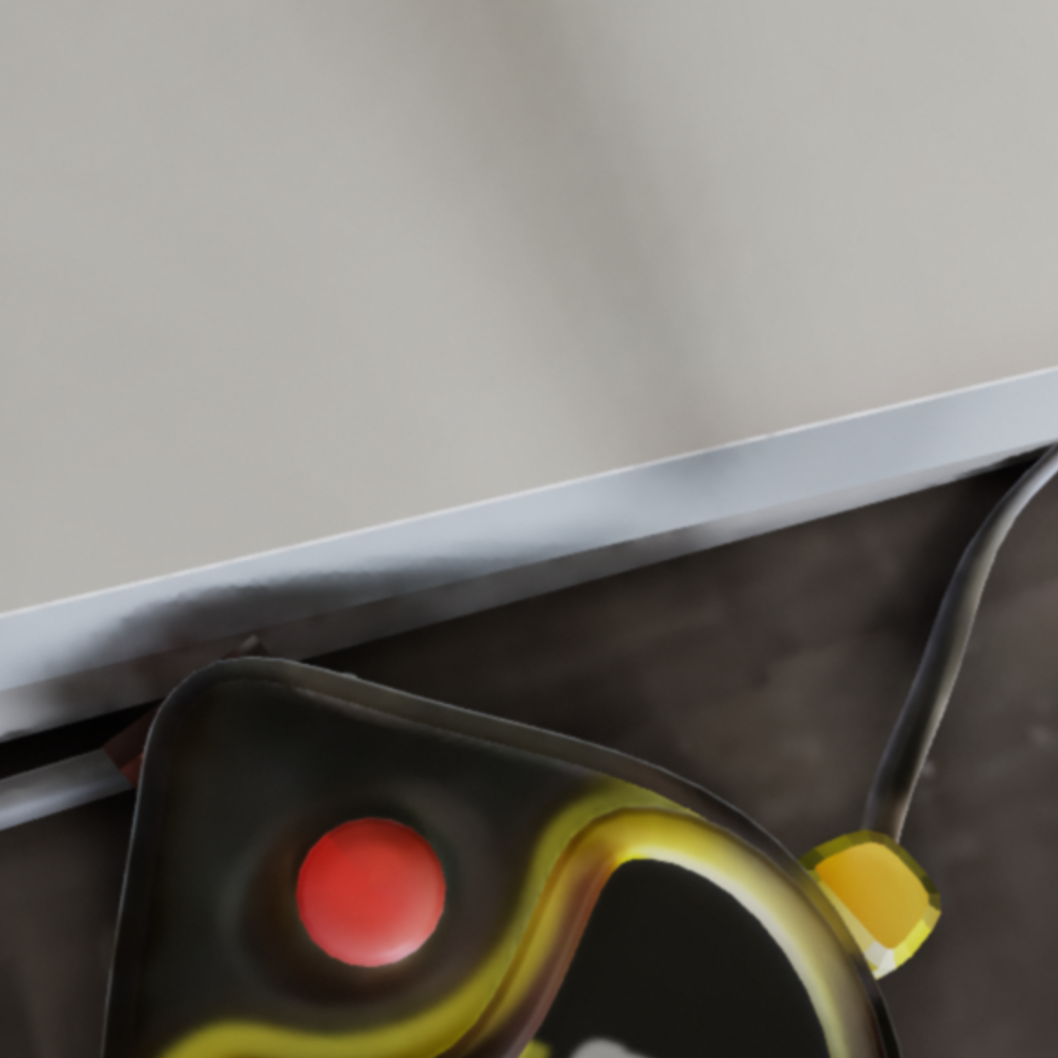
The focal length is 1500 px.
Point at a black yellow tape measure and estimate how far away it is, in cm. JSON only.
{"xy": [582, 1047], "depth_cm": 12.5}
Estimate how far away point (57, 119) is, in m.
0.154
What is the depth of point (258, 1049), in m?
0.124
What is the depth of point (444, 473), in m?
0.141
